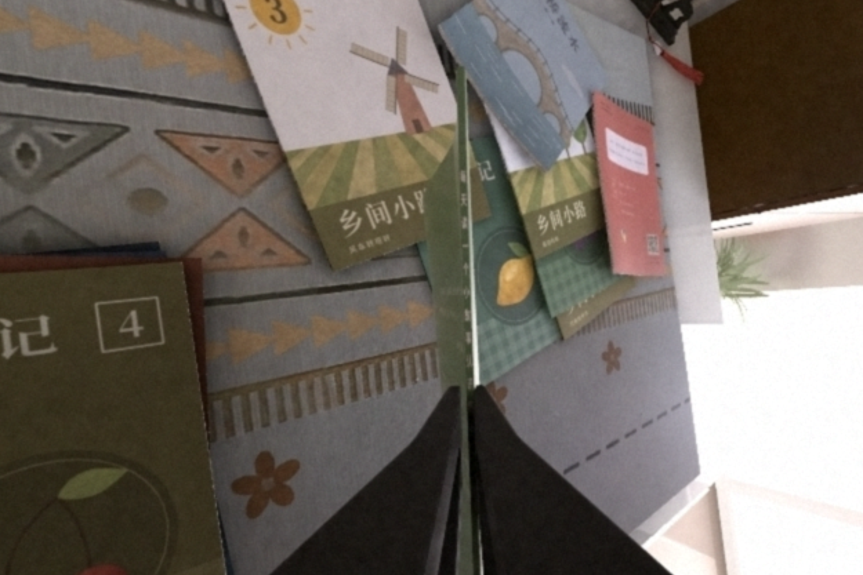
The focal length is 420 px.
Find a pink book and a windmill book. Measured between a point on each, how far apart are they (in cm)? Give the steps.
Pink book: pixel (635, 233), depth ≈ 56.9 cm
Windmill book: pixel (376, 131), depth ≈ 34.5 cm
Offset in the image plane ≈ 30.4 cm
Depth offset = 56.9 - 34.5 = 22.4 cm
Total distance = √(offset in the image plane² + depth offset²) = √(30.4² + 22.4²) = 37.8 cm
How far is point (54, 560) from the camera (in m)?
0.20
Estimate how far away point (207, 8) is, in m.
0.28
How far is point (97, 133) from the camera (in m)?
0.24
